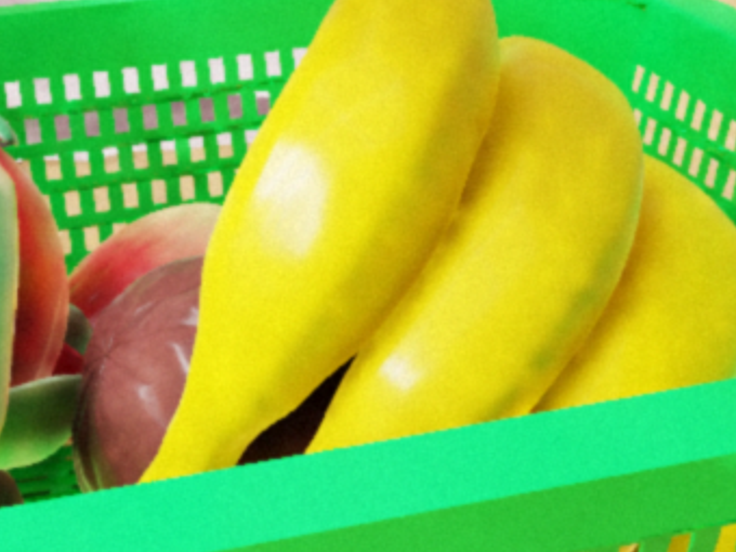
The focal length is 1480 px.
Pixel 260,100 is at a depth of 63.0cm.
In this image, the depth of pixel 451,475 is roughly 17.4cm.
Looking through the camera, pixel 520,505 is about 17.2cm away.
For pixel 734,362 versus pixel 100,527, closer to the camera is pixel 100,527.
